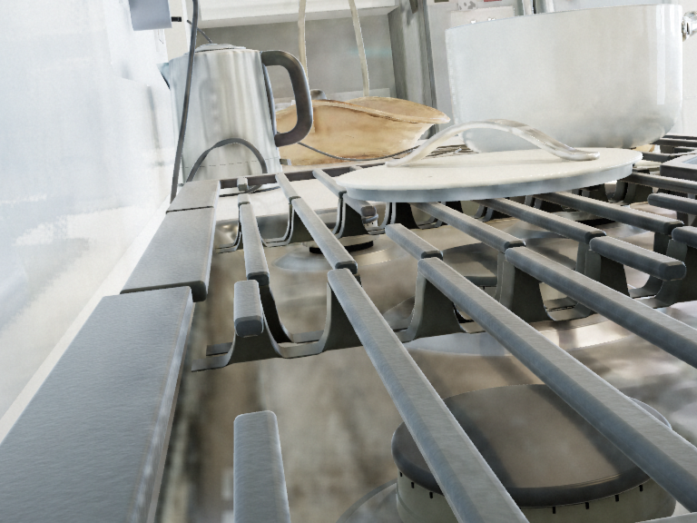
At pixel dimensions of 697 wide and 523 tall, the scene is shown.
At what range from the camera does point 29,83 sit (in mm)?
472

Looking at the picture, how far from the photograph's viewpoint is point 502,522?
0.130 m

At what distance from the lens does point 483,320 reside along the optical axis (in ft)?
0.824

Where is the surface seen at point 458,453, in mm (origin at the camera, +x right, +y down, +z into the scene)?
(20, 34, 157)

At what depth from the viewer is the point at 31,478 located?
0.167 metres

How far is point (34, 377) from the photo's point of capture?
1.328 feet

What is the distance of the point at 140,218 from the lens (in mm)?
889

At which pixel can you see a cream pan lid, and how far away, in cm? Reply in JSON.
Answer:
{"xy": [527, 179], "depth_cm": 49.2}

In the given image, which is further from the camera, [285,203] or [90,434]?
[285,203]

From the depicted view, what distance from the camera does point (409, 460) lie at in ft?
0.767

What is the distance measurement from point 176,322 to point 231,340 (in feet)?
0.600

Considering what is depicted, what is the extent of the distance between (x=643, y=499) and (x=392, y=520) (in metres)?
0.074

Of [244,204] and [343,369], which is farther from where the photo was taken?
[244,204]

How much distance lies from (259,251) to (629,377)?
6.70 inches

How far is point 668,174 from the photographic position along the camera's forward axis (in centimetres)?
58.1

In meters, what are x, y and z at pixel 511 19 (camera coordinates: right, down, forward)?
(0.126, -0.188, 0.684)

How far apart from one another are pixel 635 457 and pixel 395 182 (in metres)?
0.383

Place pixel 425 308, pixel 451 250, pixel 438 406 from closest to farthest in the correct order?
pixel 438 406, pixel 425 308, pixel 451 250
